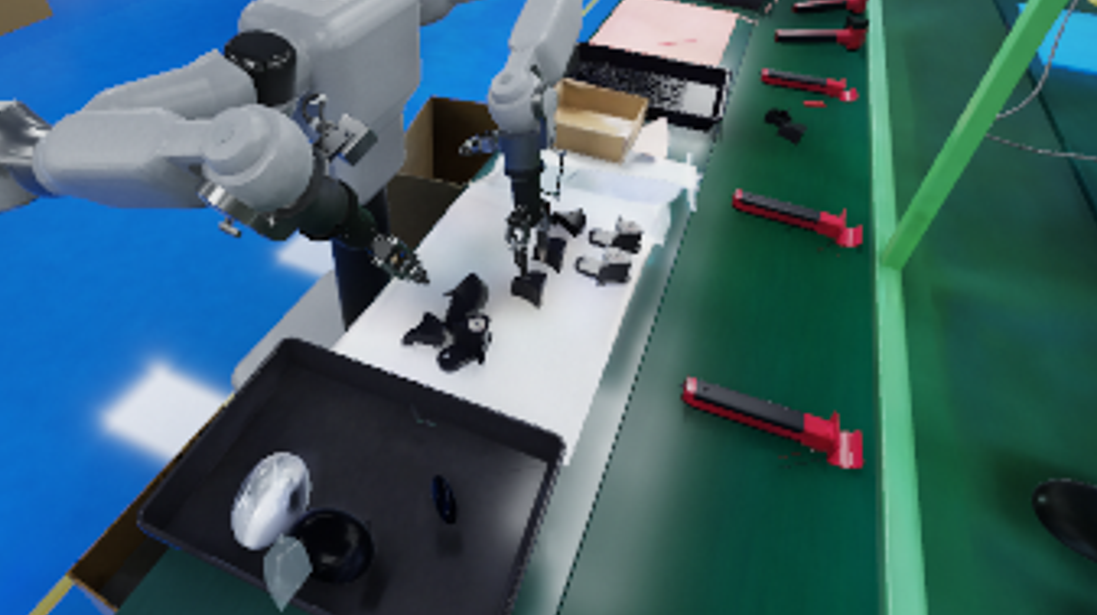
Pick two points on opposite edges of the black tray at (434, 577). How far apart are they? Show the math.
Actual span ≈ 45.8 cm
Opposite edges: (218, 416), (526, 570)
Span in pixels = √((526 − 218)² + (570 − 416)²) = 344 px
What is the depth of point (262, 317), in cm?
206.6
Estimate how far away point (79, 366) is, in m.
1.90
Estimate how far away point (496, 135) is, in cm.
102.2
